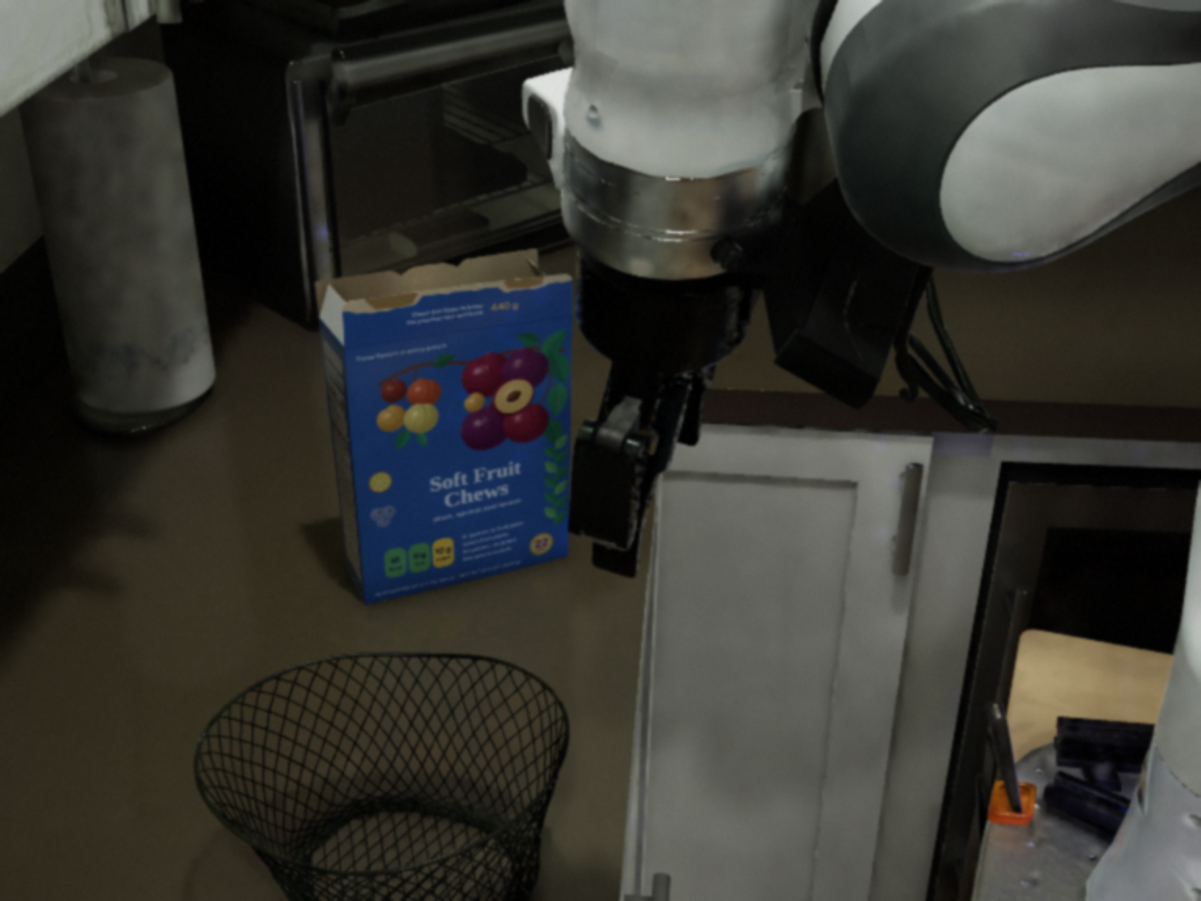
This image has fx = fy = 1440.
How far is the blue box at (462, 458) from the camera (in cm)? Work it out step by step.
Real size ~ 24.7 cm
Edge pixels: (440, 263), (477, 578)
Size in pixels = sqrt((477 - 440)**2 + (578 - 263)**2) = 317 px
Distance from the camera = focal length * real size / size in pixels = 1440 * 24.7 / 317 = 112.2 cm
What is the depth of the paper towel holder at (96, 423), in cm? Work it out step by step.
Real size ~ 11.0 cm
Edge pixels: (72, 416), (195, 410)
Size in pixels = sqrt((195 - 72)**2 + (416 - 410)**2) = 123 px
Distance from the camera = focal length * real size / size in pixels = 1440 * 11.0 / 123 = 128.8 cm
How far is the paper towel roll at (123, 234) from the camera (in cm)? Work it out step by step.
Real size ~ 12.8 cm
Edge pixels: (45, 246), (193, 225)
Size in pixels = sqrt((193 - 45)**2 + (246 - 225)**2) = 149 px
Distance from the camera = focal length * real size / size in pixels = 1440 * 12.8 / 149 = 123.7 cm
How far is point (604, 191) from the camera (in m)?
0.533
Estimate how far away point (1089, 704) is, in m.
1.163
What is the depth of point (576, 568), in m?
1.139
